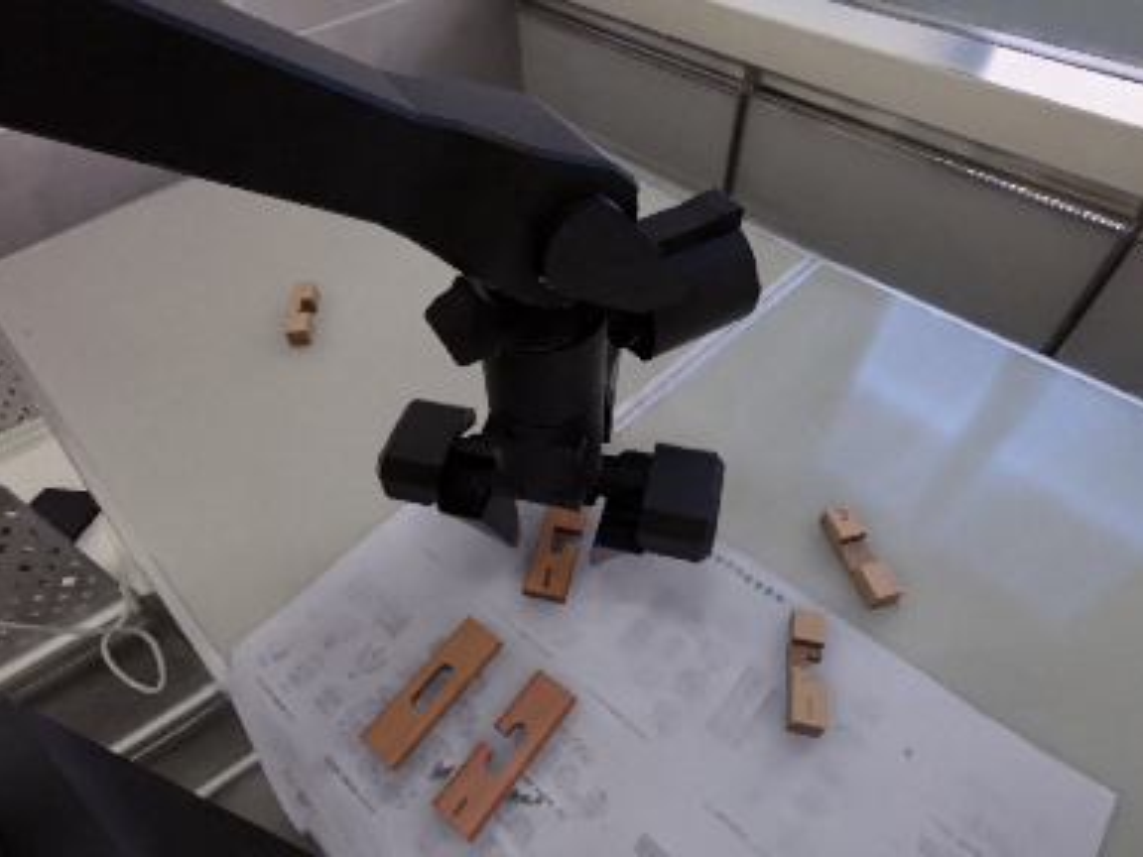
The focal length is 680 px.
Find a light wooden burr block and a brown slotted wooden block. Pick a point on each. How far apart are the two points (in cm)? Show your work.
Light wooden burr block: at (873, 587), depth: about 41.5 cm
Brown slotted wooden block: at (546, 563), depth: about 44.0 cm
Difference in the image plane: about 20.0 cm
Depth difference = 44.0 - 41.5 = 2.5 cm
Total distance = sqrt(difference in the image plane^2 + depth difference^2) = sqrt(20.0^2 + 2.5^2) = 20.2 cm
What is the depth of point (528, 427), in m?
0.31
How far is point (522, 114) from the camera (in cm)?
22.9
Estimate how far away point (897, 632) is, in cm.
41.6
